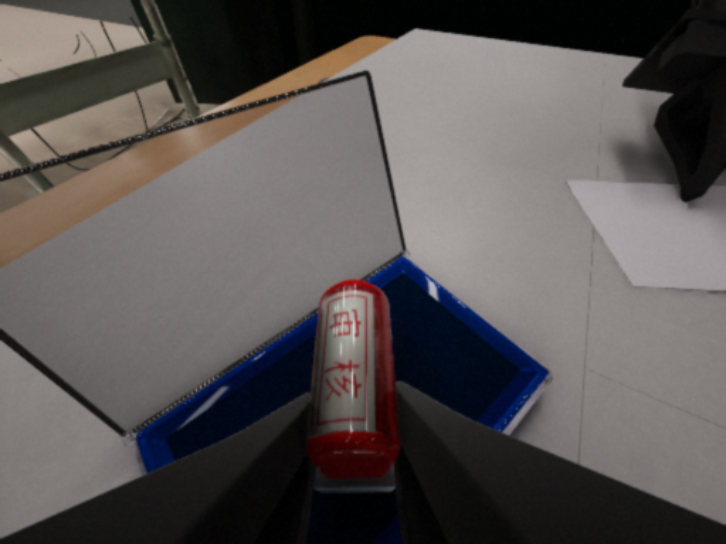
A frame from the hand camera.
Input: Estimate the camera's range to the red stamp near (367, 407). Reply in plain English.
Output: The distance between the lens and the red stamp near (367, 407) is 0.057 m.
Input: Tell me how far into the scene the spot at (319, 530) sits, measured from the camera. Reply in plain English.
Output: The spot at (319, 530) appears at a camera distance of 0.089 m.
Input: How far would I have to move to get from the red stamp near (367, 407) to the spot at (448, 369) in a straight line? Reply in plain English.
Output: The distance separating the red stamp near (367, 407) and the spot at (448, 369) is roughly 0.073 m.
